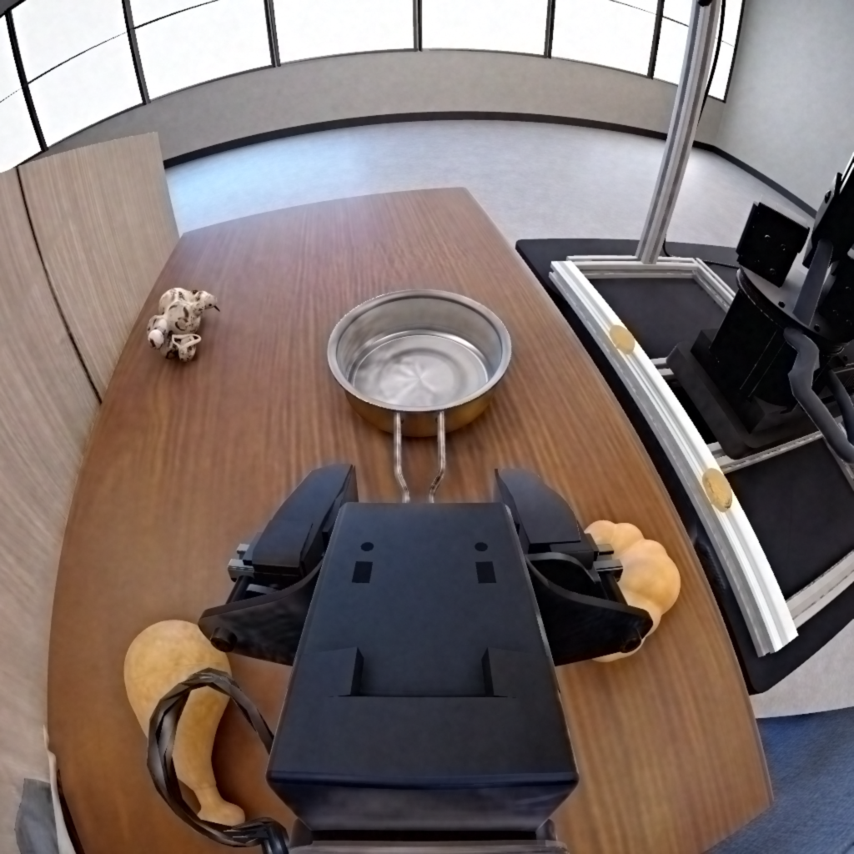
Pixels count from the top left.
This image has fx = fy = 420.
Exercise: find the lateral displacement from the fingertips to the silver metal pot at pixel x=446, y=337. [millimetres] From here, 14 millimeters to the right.
In the wrist camera image, what side-to-side and up-down translation aligns the tool tip with the spotted white toy at pixel x=181, y=320 (millimetres)? About 166 millimeters to the left and 45 millimeters up.
What left/right and up/down correction puts the point at x=834, y=601 dead ahead of the jaws (millimetres)? Move the gripper 312 millimeters to the right and 124 millimeters down.
Work out how far the gripper fingertips are from the point at x=97, y=473. [millimetres] 217 millimeters, roughly.
How far does the point at x=651, y=431 sit from the gripper fingertips (millimetres)? I estimate 235 millimeters.
Is the spotted white toy at pixel x=181, y=320 still farther away than 90 millimeters along the line the tool tip is pointing? (yes/no) Yes
How far does the hand have to reach forward to get level with the silver metal pot at pixel x=446, y=337 (millimetres)? About 151 millimeters, forward only.
if the hand moves 20 millimeters straight ahead, does it still fall short of the point at x=834, y=601
(yes/no) No
